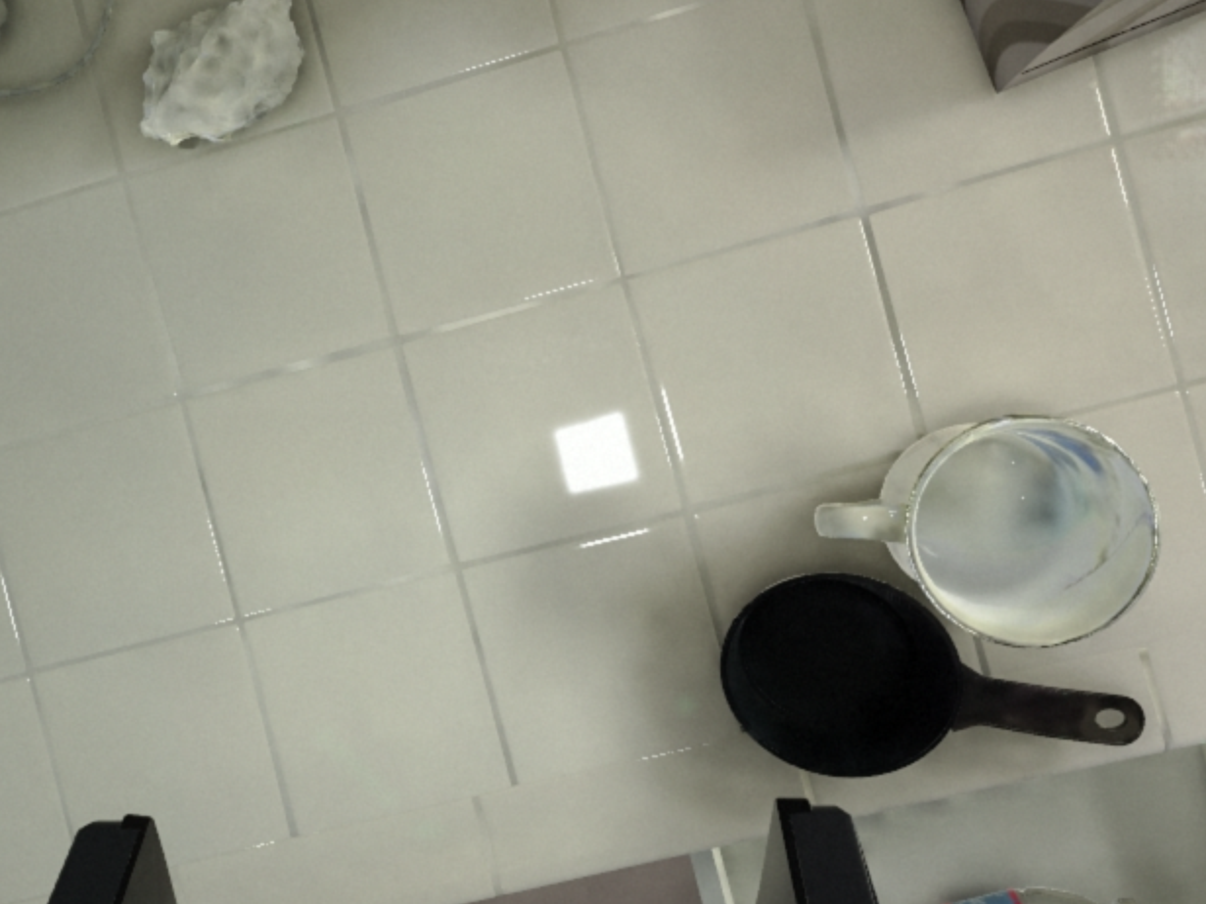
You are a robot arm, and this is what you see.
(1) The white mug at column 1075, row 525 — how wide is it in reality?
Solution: Probably around 4.2 inches.
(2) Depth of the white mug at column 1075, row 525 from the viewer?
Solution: Approximately 20.7 inches.
